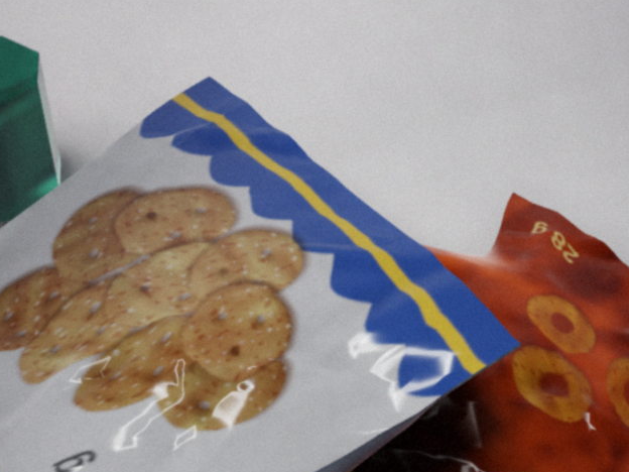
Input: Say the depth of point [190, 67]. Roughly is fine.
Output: ~22 in.
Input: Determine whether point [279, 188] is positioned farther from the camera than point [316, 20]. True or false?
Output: False.
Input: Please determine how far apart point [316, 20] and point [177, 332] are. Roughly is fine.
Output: ~9 in.
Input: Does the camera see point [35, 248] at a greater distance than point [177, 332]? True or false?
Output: True.
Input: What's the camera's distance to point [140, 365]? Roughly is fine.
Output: ~14 in.
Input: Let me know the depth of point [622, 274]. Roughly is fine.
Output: ~17 in.
